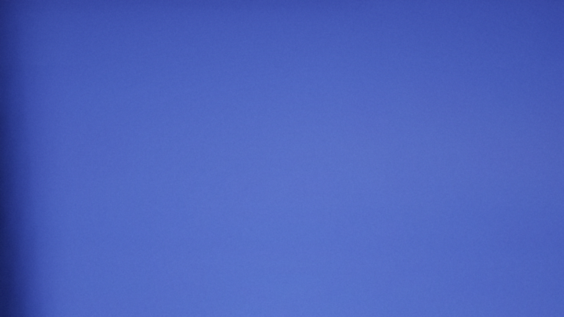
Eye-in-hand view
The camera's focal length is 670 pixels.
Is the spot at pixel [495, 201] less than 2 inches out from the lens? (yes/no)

yes

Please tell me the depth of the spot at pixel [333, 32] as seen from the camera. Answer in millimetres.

Maybe 29 millimetres.

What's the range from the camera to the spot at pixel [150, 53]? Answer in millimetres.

It's about 30 millimetres away.

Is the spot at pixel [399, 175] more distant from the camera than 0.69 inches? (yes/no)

yes

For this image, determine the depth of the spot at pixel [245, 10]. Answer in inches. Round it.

I'd say 1 inch.

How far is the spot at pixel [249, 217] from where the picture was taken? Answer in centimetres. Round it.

3 centimetres or so.

